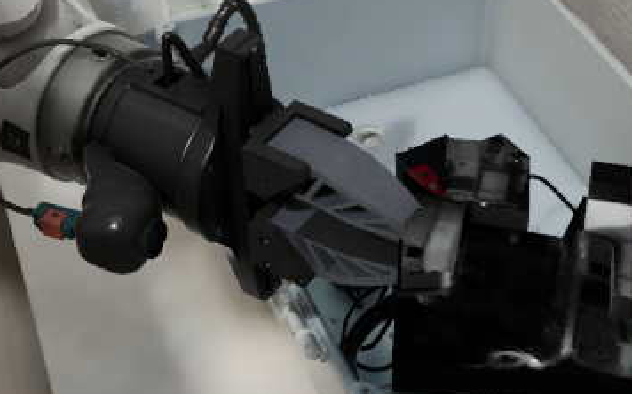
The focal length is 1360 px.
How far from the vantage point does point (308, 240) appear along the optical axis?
616mm

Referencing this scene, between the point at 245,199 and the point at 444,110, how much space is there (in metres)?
0.427

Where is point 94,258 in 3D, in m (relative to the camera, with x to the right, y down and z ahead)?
(-0.096, 0.027, 0.601)

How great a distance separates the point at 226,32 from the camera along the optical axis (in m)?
0.969

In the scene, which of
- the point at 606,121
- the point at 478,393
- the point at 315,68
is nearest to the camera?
the point at 478,393

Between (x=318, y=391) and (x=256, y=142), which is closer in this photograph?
(x=256, y=142)

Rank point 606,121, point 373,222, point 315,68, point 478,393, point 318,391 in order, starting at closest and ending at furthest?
point 478,393 → point 373,222 → point 318,391 → point 606,121 → point 315,68

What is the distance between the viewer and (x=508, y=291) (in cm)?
55.7

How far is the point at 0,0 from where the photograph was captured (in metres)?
0.665

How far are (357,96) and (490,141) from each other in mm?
422

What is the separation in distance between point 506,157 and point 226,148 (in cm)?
12.7

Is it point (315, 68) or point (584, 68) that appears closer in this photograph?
point (584, 68)

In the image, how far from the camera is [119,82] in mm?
635

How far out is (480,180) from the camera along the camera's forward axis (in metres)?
0.604

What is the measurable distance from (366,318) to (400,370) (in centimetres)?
18.3

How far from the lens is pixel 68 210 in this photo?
612 millimetres

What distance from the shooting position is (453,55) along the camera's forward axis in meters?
1.053

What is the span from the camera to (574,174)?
969 mm

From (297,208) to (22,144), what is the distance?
0.137 meters

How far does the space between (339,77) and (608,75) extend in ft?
0.707

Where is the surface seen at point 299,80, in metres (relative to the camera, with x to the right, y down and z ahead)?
(-0.013, -0.087, 1.013)

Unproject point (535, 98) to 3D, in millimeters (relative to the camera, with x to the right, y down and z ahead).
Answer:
(162, -73, 1003)

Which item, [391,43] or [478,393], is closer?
[478,393]
